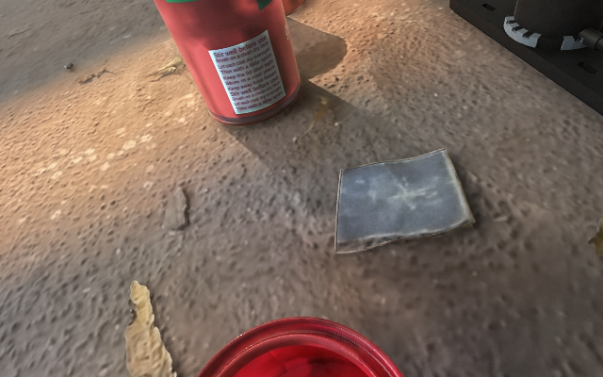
How much farther away does pixel (x=260, y=17) sit than the dry leaf located at (x=139, y=363)? Measure in inches. Round it. Digits only.

2

Need to know if pixel (x=268, y=81) is further from the camera than pixel (x=406, y=197).

yes

Distance from the dry leaf located at (x=139, y=363) to pixel (x=176, y=17)? Measure in inches. Round it. Digits only.

8

From the camera, how far is pixel (x=176, y=17)? Measure in inches. Round it. Digits only.

10

Give the depth of pixel (x=584, y=0) relative to the camera. Measure in inches. Round it. Digits only.

10

What's the range from the camera to pixel (x=238, y=73)? Measure in inches. Round it. Digits only.

11

distance from pixel (x=268, y=81) to pixel (x=584, y=0)? Measure in inches. Round it. Digits only.

9

Give me the range from the camera to pixel (x=397, y=215). Measure in inches. Round it. Digits only.

9

